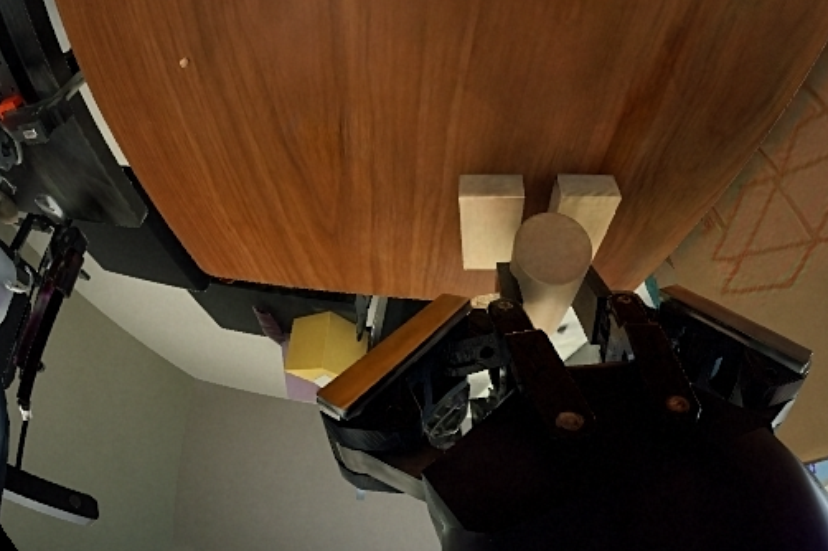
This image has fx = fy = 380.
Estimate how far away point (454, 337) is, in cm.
11.1
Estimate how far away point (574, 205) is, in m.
0.164
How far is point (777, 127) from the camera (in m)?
0.152
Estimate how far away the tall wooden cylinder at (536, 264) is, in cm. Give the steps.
Physical span: about 3.0 cm
Edges: (511, 252), (579, 286)
Span in the image = sqrt((579 - 511)^2 + (286 - 252)^2) = 76 px
Depth = focal length * physical span / span in the image = 380 * 3.0 / 76 = 15.0 cm
